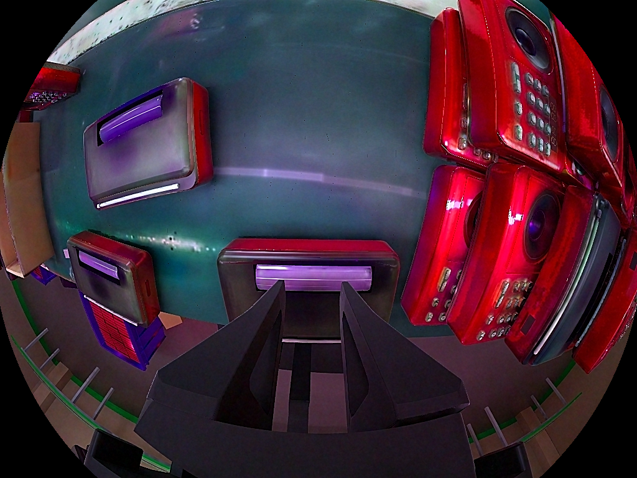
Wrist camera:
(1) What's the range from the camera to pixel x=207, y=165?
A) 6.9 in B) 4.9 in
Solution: B) 4.9 in
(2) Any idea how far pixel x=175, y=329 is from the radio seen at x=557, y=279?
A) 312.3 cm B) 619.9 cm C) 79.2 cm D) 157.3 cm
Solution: D) 157.3 cm
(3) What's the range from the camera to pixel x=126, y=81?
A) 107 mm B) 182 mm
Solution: A) 107 mm
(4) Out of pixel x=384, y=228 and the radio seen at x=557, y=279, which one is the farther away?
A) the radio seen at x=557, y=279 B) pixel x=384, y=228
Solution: B) pixel x=384, y=228
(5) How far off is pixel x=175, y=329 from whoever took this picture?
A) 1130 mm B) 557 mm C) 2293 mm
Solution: A) 1130 mm
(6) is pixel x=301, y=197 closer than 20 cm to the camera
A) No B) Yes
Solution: B) Yes
